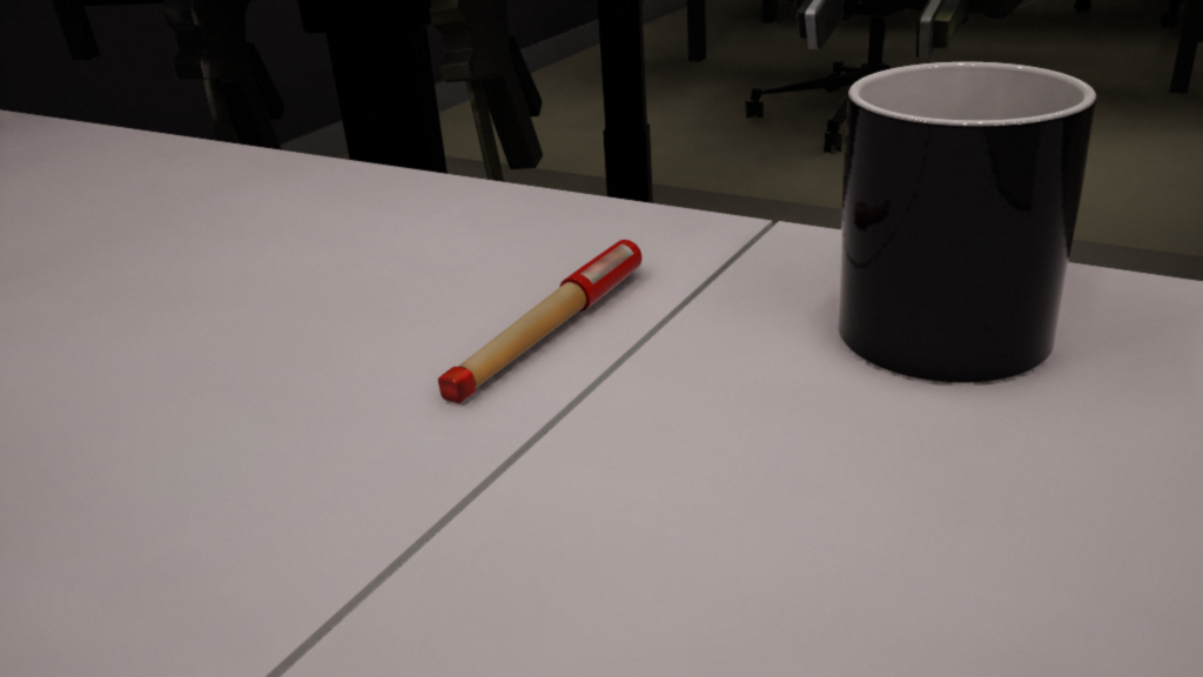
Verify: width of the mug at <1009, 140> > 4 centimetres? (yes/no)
yes
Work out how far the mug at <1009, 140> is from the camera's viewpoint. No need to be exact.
32 centimetres
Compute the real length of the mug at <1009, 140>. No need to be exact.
13 centimetres
